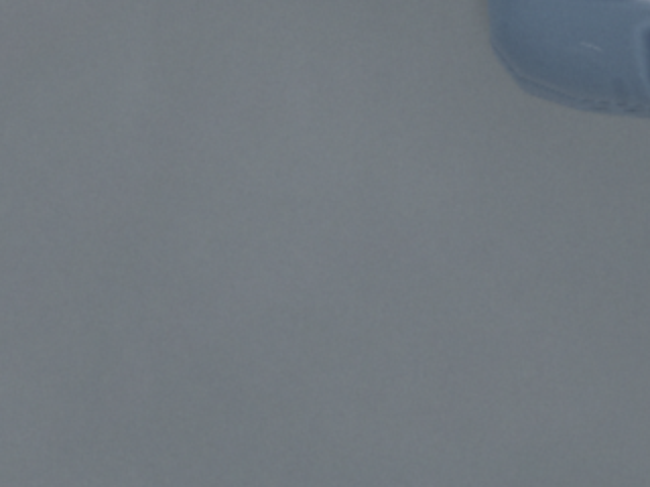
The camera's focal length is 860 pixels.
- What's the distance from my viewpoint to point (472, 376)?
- 15.6 centimeters
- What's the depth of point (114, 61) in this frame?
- 16.9 centimeters
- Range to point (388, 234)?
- 15.8 centimeters
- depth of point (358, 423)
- 16.2 centimeters
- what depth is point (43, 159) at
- 17.5 centimeters
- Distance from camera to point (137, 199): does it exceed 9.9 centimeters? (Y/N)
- Y
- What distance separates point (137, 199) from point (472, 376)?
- 7.3 centimeters
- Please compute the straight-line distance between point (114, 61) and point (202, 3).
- 2.1 centimeters
